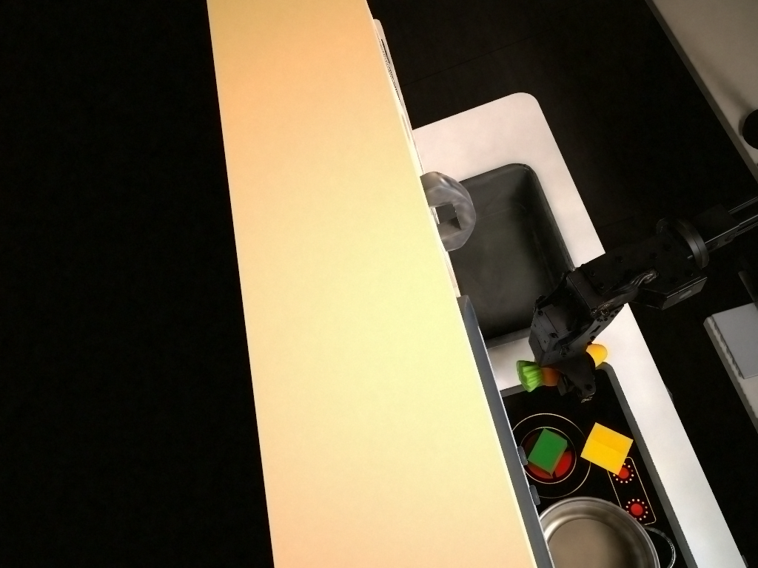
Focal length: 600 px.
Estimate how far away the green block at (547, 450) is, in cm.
67.5
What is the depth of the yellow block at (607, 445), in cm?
63.2
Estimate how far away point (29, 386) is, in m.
1.116
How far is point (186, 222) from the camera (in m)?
1.690
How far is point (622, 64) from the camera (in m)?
1.490
